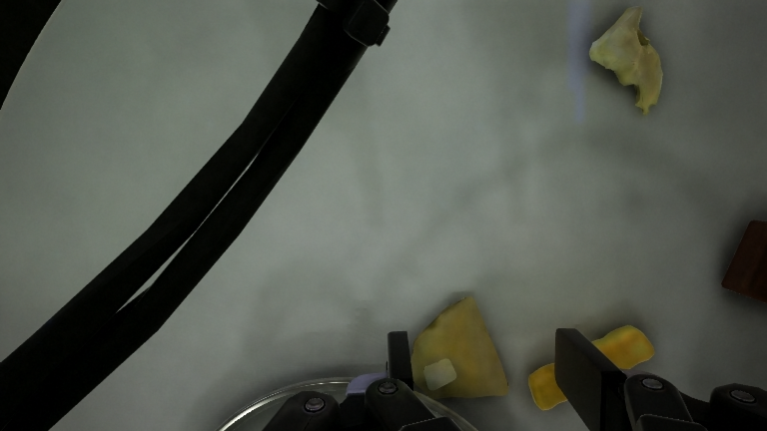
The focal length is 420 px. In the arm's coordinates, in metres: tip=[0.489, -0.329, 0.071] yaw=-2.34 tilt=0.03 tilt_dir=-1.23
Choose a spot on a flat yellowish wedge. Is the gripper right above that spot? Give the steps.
Flat yellowish wedge: pixel (446, 348)
Going straight down, the gripper lands at: (464, 320)
Gap right in the image ≈ -0.008 m
Gap up in the image ≈ -0.012 m
Image right, in the arm's axes = (cos(yaw), sin(yaw)) = (cos(-2.34), sin(-2.34)) = (-0.696, -0.718)
Image up, in the arm's axes = (-sin(yaw), cos(yaw)) = (0.718, -0.696)
Move = gap right × image right + gap up × image up = -0.008 × (-0.696, -0.718) + (-0.012) × (0.718, -0.696) = (-0.003, 0.014) m
Goal = tip + move = (0.489, -0.329) + (-0.003, 0.014) = (0.486, -0.315) m
Length of the move = √((-0.003)² + 0.014²) = 0.014 m
Lined up (within 0.02 m)? 0.014 < 0.02, so yes
